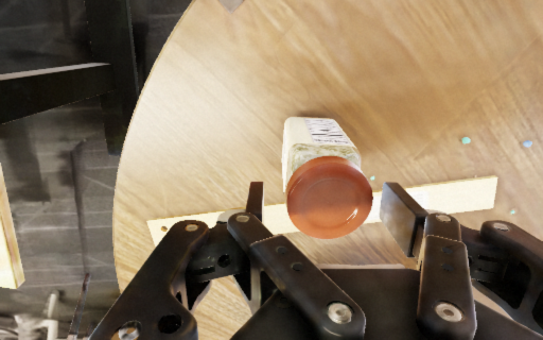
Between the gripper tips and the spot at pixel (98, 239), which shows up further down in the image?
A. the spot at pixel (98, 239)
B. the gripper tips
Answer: A.
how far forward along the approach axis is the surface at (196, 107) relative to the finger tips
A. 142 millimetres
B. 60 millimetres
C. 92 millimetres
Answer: C.
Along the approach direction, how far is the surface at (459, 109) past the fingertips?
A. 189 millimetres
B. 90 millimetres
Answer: B.
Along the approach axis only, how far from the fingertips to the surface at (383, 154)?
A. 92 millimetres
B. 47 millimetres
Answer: A.
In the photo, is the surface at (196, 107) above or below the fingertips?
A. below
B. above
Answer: B.
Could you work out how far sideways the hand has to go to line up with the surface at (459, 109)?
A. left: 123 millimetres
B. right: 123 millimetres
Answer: B.
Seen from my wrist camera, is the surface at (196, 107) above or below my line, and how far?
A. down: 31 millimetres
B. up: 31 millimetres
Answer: B.
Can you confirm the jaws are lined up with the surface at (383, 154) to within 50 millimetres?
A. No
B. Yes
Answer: A.
